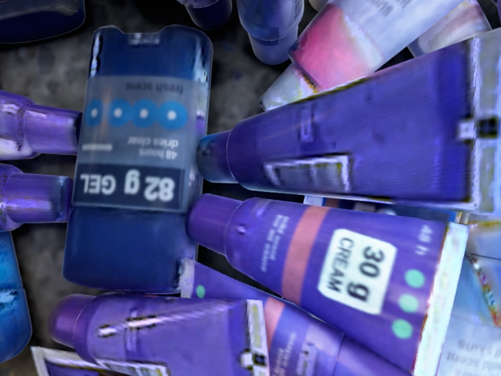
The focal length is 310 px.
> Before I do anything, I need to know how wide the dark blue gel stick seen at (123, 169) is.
5.7 cm
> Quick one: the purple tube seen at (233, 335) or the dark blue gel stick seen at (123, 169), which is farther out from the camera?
The dark blue gel stick
